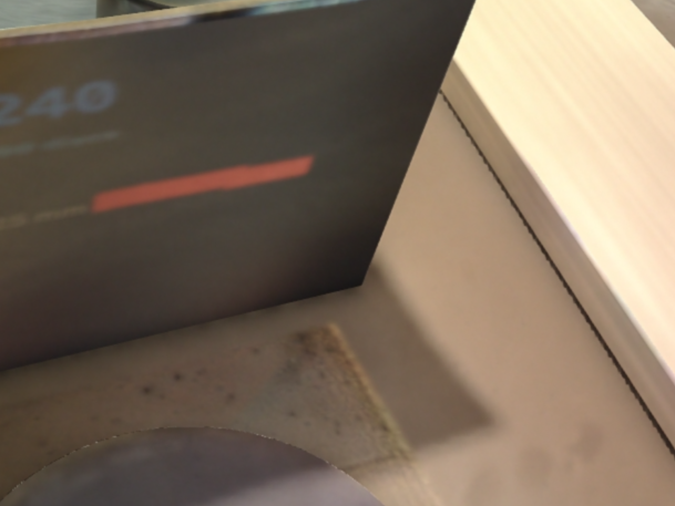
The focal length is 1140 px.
how far behind the spot at 461,368, depth-wise, is the spot at 540,75? Tell me briefly.
Answer: Something like 3.5 inches.
how far behind the spot at 282,289, depth-wise, is the spot at 522,147? Tell me briefly.
Answer: Something like 2.1 inches.
If you measured straight from the spot at 540,75 to the spot at 282,289 with a ruler, what would you get? Tell me briefly.
Answer: Around 5.9 inches.
How far away from the viewer does the spot at 119,246 sit? Tell me briefly.
Answer: It's roughly 11.5 inches from the lens.
What distance separates the spot at 119,246 from the spot at 8,10? Tell me briefly.
Answer: 2.6 inches or so.
